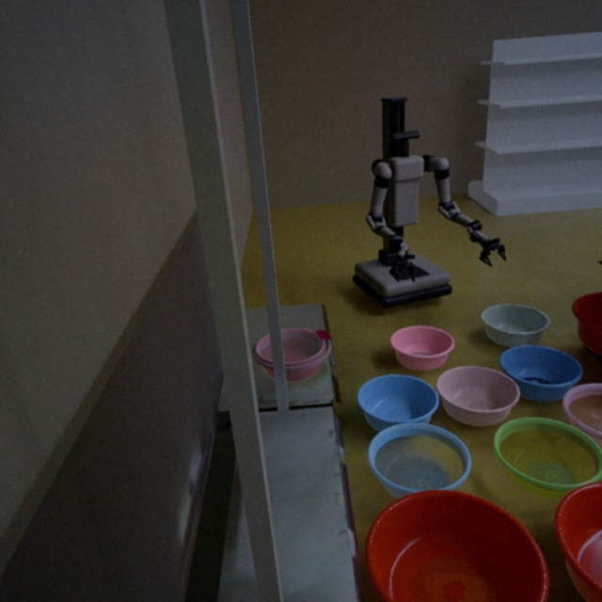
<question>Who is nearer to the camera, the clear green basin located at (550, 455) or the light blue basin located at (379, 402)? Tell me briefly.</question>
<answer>The clear green basin, it seems.</answer>
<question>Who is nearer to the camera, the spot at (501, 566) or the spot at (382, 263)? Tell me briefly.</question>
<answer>The spot at (501, 566), it seems.</answer>
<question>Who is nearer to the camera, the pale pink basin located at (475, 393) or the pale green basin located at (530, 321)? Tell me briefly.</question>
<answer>The pale pink basin, it seems.</answer>
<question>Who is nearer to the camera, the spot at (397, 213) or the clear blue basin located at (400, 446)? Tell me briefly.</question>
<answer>The clear blue basin located at (400, 446), it seems.</answer>
